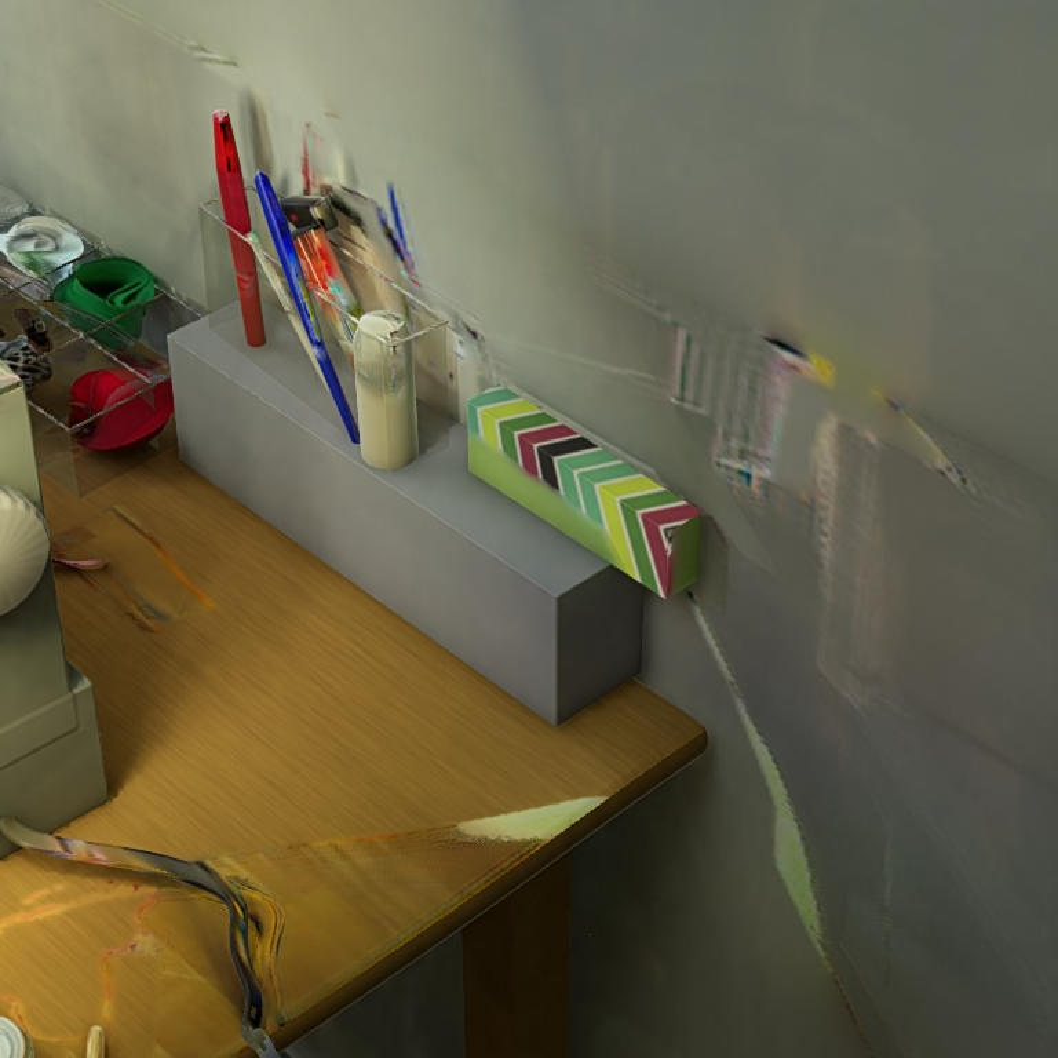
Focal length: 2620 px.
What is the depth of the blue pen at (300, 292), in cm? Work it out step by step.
Physical size: about 16.1 cm
Endpoints: (260, 170), (347, 432)
Size in pixels = sqrt((347 - 260)^2 + (432 - 170)^2) = 276 px
Depth = focal length * physical size / size in pixels = 2620 * 16.1 / 276 = 152.8 cm
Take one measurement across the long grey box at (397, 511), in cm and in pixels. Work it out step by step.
Physical size: about 12.0 cm
Endpoints: (349, 579), (460, 424)
Size in pixels = sqrt((460 - 349)^2 + (579 - 424)^2) = 191 px
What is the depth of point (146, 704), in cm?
151.2
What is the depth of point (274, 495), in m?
1.621
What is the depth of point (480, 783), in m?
1.460
